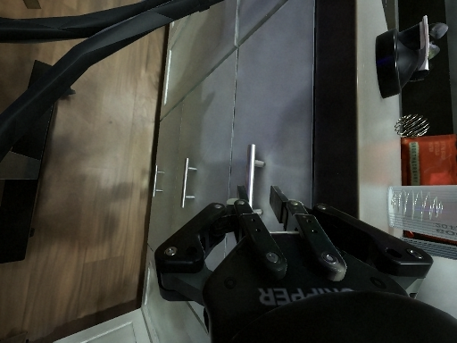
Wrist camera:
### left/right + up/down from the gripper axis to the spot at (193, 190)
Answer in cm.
To line the gripper up with the spot at (193, 190) in its own frame, it should move 12.7 centimeters to the left and 10.8 centimeters down.

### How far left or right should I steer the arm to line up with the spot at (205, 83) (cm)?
About 9.3 centimeters to the left.

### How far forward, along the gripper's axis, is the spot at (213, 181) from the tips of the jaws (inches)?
Approx. 7.2 inches.

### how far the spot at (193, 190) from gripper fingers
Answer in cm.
29.6 centimeters, roughly.

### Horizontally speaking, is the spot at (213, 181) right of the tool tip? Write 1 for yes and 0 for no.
0

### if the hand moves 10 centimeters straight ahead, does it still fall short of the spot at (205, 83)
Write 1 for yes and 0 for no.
1

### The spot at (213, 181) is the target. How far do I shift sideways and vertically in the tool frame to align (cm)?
You'd move 6.3 centimeters to the left and 5.7 centimeters down.

